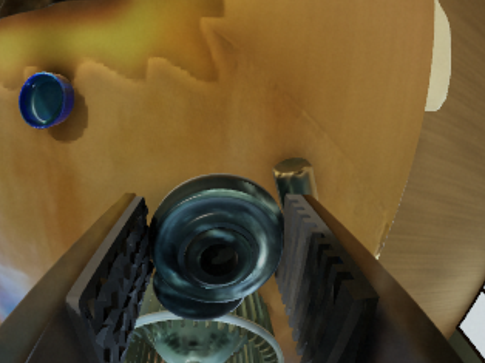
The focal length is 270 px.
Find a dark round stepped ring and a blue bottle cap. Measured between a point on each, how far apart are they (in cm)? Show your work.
Dark round stepped ring: pixel (195, 271), depth ~ 6.2 cm
Blue bottle cap: pixel (44, 104), depth ~ 16.3 cm
Offset in the image plane ~ 14.8 cm
Depth offset = 16.3 - 6.2 = 10.1 cm
Total distance = sqrt(offset in the image plane**2 + depth offset**2) = sqrt(14.8**2 + 10.1**2) = 17.9 cm
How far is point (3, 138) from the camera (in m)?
0.183
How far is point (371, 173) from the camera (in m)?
0.198
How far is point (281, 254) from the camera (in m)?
0.064
